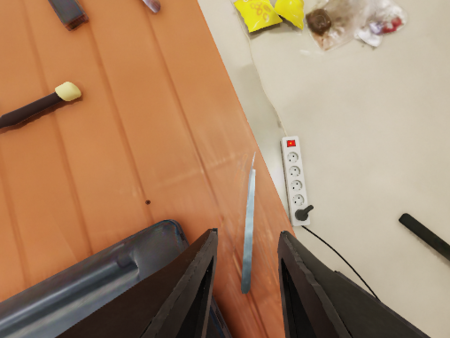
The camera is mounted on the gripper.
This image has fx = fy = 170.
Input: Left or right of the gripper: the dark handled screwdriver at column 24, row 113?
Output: left
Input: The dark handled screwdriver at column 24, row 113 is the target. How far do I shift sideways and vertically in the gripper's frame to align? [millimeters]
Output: left: 206mm, then up: 57mm
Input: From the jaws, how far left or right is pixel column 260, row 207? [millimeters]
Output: right: 11mm
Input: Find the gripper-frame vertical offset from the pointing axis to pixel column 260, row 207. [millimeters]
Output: down: 17mm
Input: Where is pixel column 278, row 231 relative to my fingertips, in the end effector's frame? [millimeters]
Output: right: 27mm, then down: 34mm, then forward: 43mm
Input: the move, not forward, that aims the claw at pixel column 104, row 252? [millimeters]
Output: left: 110mm, then down: 37mm
